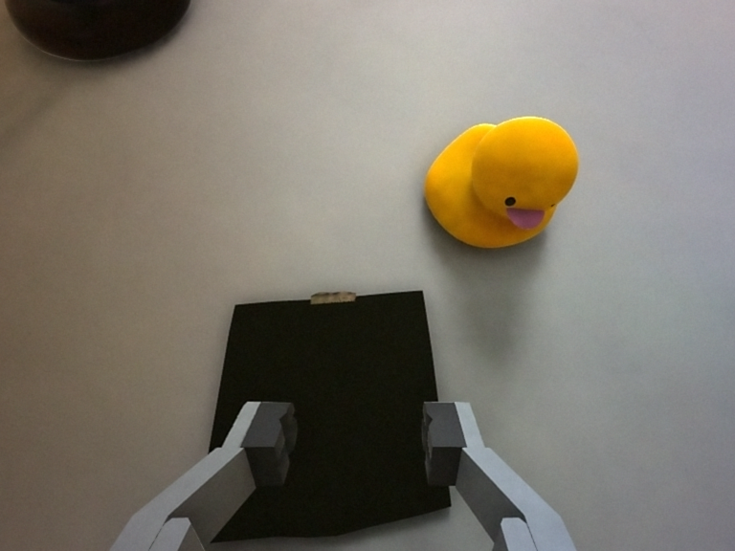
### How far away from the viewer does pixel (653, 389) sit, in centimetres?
~13.6 cm.

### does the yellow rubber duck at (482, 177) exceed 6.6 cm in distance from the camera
Yep.

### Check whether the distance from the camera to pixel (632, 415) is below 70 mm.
Nope.

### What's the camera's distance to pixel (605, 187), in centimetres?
~16.9 cm.

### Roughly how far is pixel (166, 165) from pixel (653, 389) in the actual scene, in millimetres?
~290 mm.

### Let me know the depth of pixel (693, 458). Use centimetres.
~12.7 cm.

